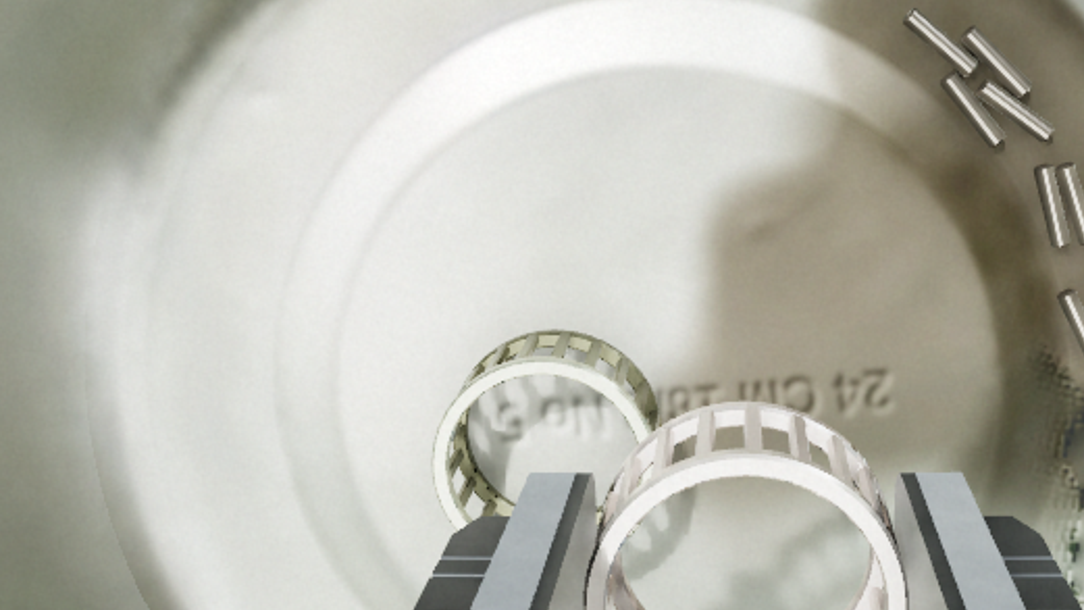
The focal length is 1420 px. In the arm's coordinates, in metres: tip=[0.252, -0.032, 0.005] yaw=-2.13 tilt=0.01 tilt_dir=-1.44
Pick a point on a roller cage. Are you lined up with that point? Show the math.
Roller cage: at (479, 377)
Going straight down, the gripper lands at: (740, 378)
Error right in the picture ≈ -0.039 m
Error up in the picture ≈ 0.005 m
Picture right, in the arm's axes = (cos(yaw), sin(yaw)) = (cos(-2.13), sin(-2.13)) = (-0.531, -0.848)
Picture up, in the arm's axes = (-sin(yaw), cos(yaw)) = (0.848, -0.531)
Move = error right × picture right + error up × picture up = -0.039 × (-0.531, -0.848) + 0.005 × (0.848, -0.531) = (0.025, 0.030) m
Goal = tip + move = (0.252, -0.032) + (0.025, 0.030) = (0.277, -0.002) m
Length of the move = √(0.025² + 0.030²) = 0.039 m
Lined up (within 0.02 m)? 0.039 ≥ 0.02, so no
